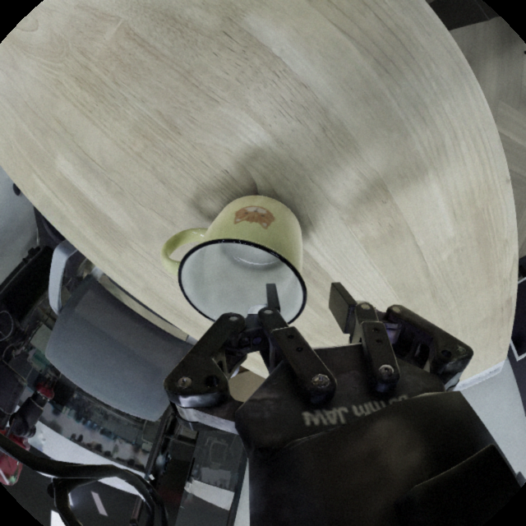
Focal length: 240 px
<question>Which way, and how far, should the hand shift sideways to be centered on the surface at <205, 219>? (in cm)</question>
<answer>Looks like 8.6 cm to the left.</answer>
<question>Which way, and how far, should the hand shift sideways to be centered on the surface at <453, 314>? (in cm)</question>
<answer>Looks like 25.7 cm to the right.</answer>
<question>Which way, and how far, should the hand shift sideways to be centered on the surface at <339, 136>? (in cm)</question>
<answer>Looks like 3.2 cm to the right.</answer>
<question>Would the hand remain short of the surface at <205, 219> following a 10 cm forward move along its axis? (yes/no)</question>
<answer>No</answer>
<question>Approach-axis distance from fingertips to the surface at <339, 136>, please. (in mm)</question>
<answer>31 mm ahead.</answer>
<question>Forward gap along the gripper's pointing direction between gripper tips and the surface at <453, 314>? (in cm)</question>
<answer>Roughly 6.6 cm ahead of the tips.</answer>
